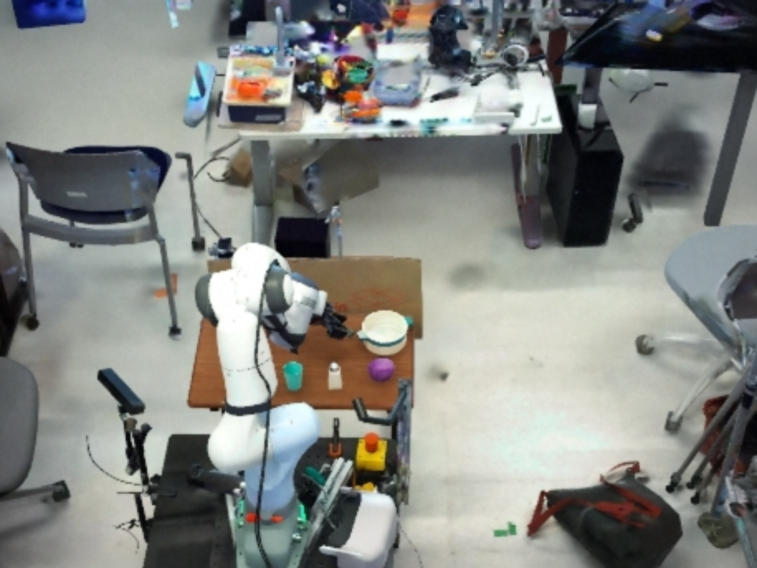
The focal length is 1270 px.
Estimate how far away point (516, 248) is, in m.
4.966
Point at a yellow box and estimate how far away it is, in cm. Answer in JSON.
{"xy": [369, 454], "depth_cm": 324.4}
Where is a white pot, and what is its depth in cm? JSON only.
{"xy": [377, 327], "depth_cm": 358.0}
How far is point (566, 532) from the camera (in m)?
3.991
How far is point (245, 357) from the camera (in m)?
2.710
